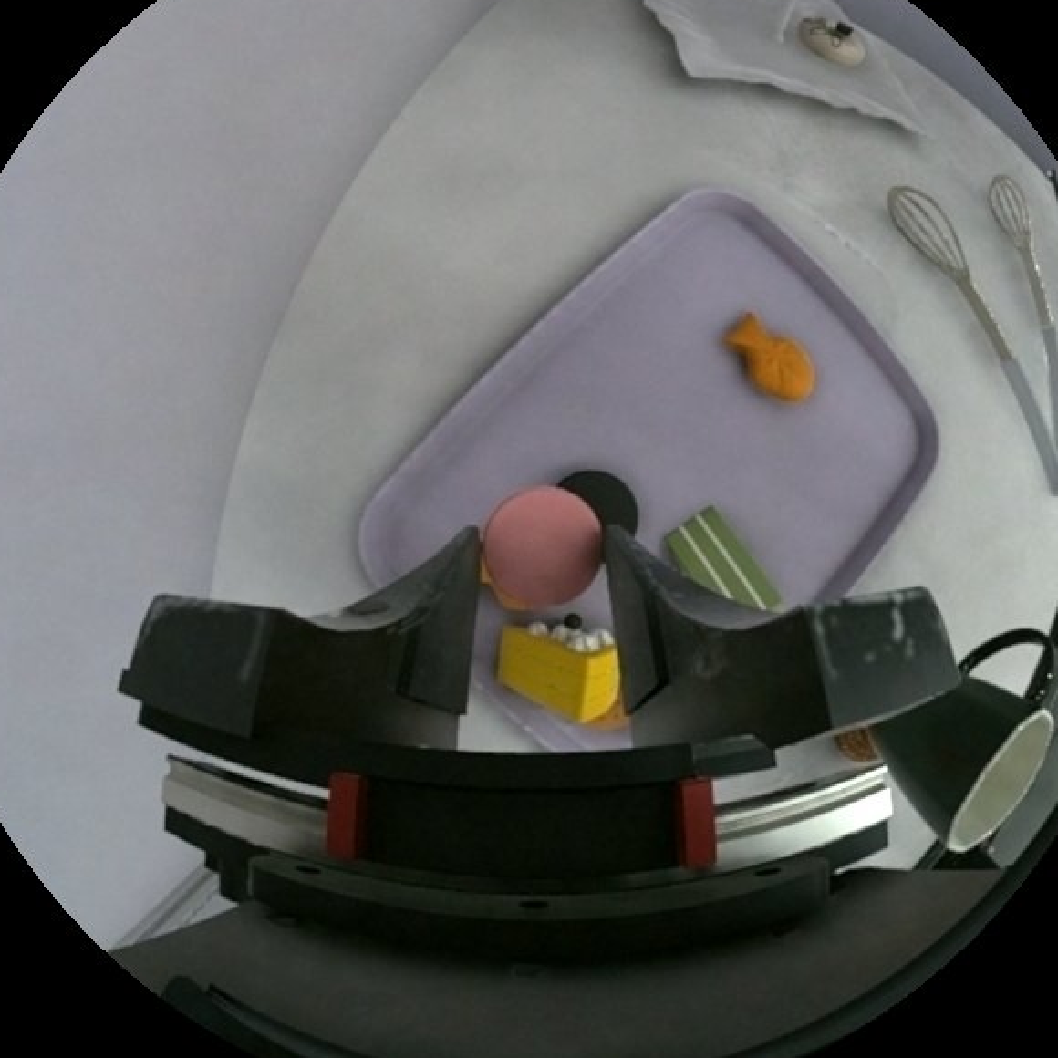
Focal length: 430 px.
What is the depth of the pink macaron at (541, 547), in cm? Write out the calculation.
Physical size ~ 4.4 cm
Endpoints: (481, 547), (603, 547)
Size in the image = 603 - 481 = 122 px
Distance = focal length * physical size / size in the image = 430 * 4.4 / 122 = 15.5 cm
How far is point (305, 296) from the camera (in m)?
0.232
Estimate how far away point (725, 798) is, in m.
0.216
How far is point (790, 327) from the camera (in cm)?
20.1
